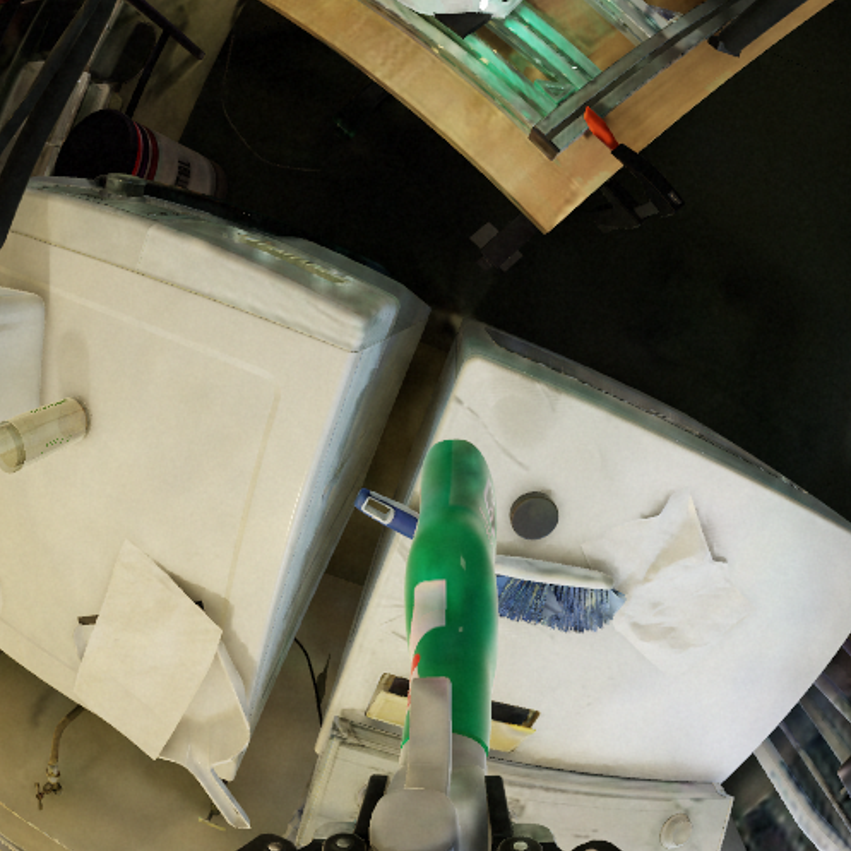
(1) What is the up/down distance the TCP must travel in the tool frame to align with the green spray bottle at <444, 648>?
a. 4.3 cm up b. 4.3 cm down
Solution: a.
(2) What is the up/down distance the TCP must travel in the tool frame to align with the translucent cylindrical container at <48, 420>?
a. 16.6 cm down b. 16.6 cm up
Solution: b.
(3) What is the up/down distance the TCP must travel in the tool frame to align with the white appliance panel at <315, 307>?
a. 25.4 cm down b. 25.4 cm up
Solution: b.
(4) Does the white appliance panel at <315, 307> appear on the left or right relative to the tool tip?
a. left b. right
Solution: a.
